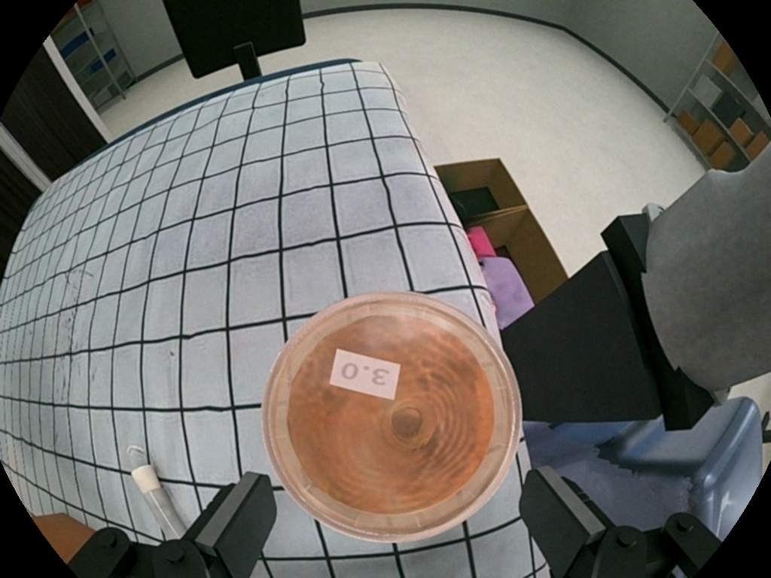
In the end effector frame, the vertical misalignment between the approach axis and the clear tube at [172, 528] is 2.8 inches down.
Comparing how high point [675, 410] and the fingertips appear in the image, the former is higher.
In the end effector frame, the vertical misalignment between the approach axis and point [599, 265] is 3.4 inches up.
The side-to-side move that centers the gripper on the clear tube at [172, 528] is 5.1 inches to the left.
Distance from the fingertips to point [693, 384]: 8.6 inches.
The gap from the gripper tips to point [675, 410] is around 8.2 inches.
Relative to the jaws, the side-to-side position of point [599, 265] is 6.6 inches to the right.
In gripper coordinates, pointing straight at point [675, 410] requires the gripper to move down.
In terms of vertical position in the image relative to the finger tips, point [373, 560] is further down.
